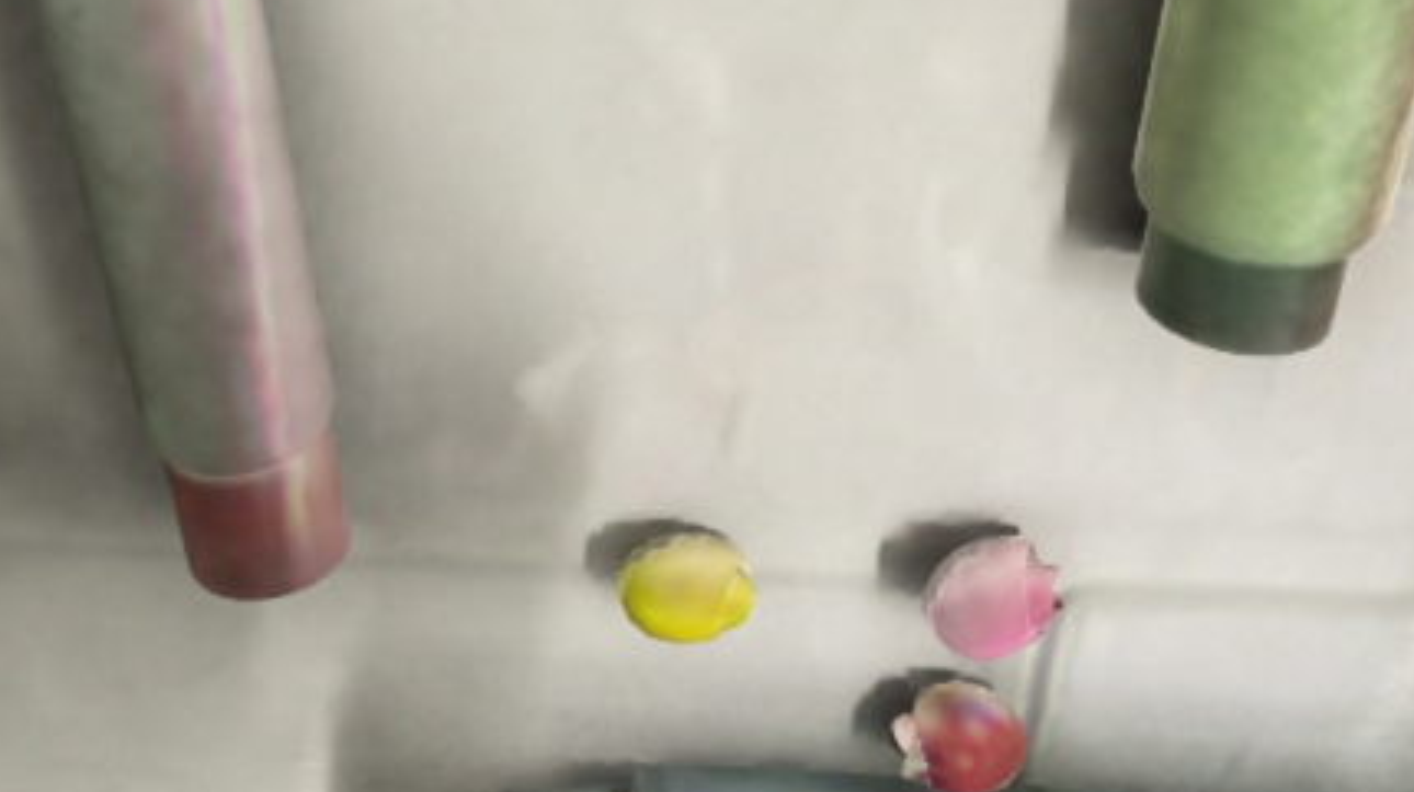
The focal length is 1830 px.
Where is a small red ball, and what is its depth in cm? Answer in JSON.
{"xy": [968, 718], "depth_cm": 14.6}
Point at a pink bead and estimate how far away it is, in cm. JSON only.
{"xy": [1007, 596], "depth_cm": 13.6}
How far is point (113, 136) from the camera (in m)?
0.108
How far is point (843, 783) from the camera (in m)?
0.154
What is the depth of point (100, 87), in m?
0.106
